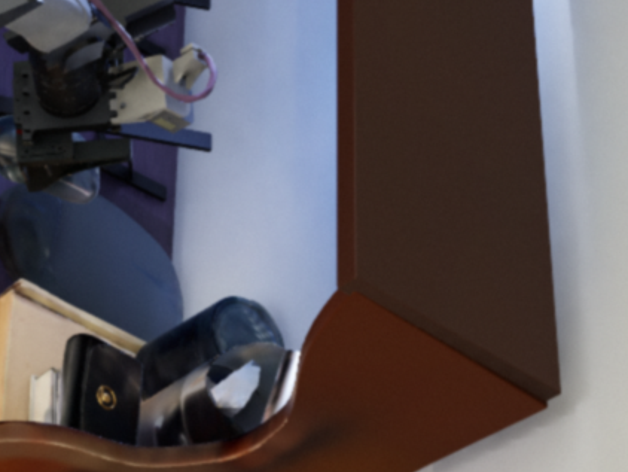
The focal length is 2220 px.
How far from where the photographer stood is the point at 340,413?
1720 mm

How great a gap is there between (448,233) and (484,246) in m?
0.040

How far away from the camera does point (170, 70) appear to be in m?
1.960

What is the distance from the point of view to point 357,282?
1583 millimetres

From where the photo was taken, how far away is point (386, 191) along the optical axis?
5.422ft

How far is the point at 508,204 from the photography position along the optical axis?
5.788 ft

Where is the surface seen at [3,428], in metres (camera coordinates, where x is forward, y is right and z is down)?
(1.791, -0.252, 0.156)

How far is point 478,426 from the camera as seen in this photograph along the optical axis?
172.9 cm

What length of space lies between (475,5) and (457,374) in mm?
356

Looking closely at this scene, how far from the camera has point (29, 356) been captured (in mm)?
1974

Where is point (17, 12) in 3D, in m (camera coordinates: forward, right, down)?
(1.585, -0.213, -0.160)

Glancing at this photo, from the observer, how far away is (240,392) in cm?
191.4

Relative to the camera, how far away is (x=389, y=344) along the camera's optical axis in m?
1.644

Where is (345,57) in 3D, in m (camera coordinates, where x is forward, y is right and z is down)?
(1.711, 0.024, -0.137)
